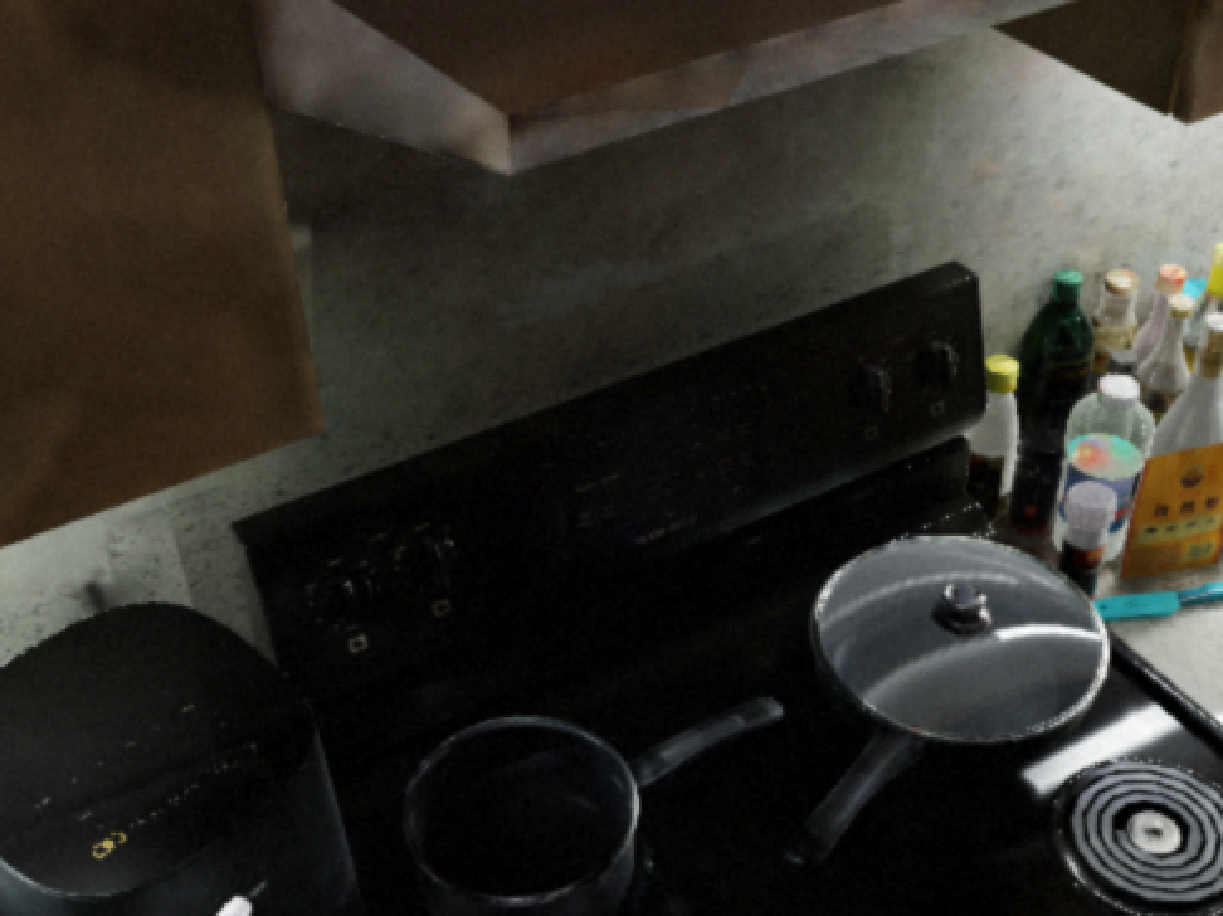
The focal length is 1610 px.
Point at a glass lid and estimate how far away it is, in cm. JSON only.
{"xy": [929, 665], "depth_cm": 143.5}
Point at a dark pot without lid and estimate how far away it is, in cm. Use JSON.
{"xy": [486, 864], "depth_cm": 137.3}
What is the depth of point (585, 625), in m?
1.519
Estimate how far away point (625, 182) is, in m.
1.398
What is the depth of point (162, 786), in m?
1.158
